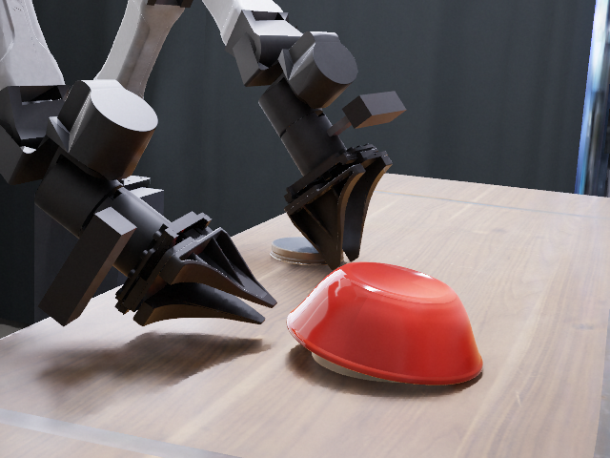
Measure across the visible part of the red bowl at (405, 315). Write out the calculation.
Real size ≈ 14.2 cm
Edge pixels: (303, 300), (476, 343)
Size in the image = √((476 − 303)² + (343 − 300)²) = 178 px
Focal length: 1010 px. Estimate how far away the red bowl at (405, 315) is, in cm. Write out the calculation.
Depth = focal length × real size / size in the image = 1010 × 14.2 / 178 = 80.6 cm
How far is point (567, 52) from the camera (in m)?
2.77
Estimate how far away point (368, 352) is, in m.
0.75
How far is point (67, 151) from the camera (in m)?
0.79
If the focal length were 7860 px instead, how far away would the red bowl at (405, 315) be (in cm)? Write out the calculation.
Depth = focal length × real size / size in the image = 7860 × 14.2 / 178 = 627.0 cm
